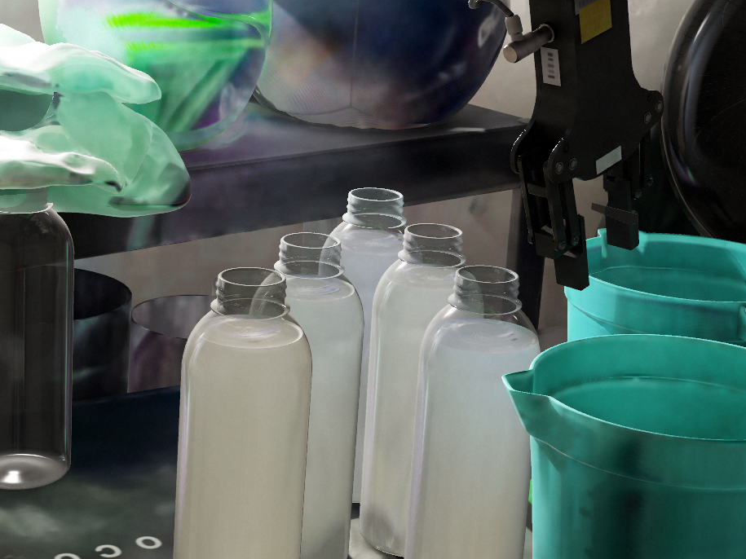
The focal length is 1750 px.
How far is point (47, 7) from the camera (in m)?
1.347
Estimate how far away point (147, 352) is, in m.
1.458
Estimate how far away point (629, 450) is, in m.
0.808
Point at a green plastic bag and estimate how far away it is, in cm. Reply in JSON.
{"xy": [121, 165], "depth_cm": 114.2}
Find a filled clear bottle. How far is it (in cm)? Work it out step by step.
Pixel: (256, 383)
Edges: (179, 411), (308, 417)
Span in pixels = √((308 − 179)² + (417 − 411)²) = 129 px
Real span ≈ 6.8 cm
Distance = focal length × real span ÷ span in pixels = 1750 × 6.8 ÷ 129 = 92.2 cm
